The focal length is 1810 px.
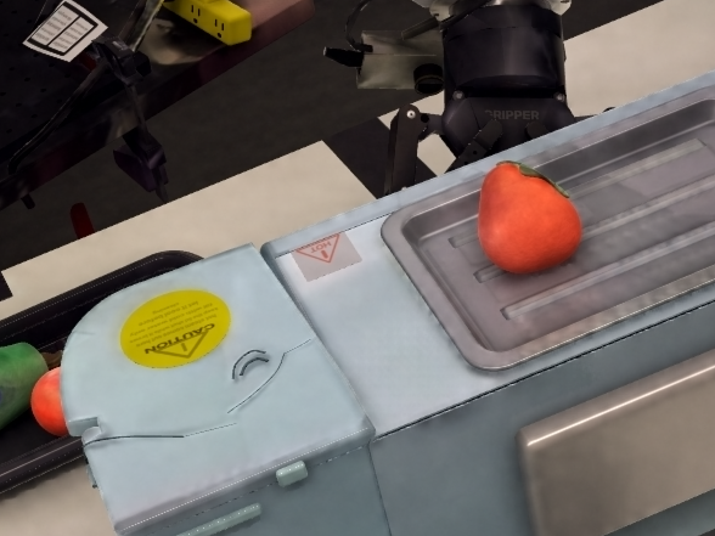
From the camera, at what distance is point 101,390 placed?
3.147 feet

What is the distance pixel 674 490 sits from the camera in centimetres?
98.9

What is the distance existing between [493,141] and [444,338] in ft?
0.597

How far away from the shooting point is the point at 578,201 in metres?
1.027

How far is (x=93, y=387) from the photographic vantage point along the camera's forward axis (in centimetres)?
96.3

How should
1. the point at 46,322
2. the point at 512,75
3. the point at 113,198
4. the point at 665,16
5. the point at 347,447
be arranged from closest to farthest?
the point at 347,447 < the point at 512,75 < the point at 46,322 < the point at 665,16 < the point at 113,198

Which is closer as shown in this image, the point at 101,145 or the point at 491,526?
the point at 491,526

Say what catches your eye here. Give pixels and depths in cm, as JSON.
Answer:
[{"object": "power strip", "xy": [192, 5], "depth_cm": 157.0}, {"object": "toy strawberry", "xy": [545, 215], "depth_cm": 96.3}]

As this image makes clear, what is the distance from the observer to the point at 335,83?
2838mm

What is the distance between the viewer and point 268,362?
952mm

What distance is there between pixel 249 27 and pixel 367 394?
0.687 metres

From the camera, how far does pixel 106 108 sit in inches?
59.85

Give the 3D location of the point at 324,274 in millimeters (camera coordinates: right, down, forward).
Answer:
(-19, 3, 1007)

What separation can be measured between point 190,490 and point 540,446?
18.1 cm

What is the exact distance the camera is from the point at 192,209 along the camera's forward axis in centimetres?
140.3

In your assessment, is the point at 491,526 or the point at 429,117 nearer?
the point at 491,526

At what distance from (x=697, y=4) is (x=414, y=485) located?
0.695 m

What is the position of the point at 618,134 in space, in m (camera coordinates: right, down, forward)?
(0.150, -0.077, 1.046)
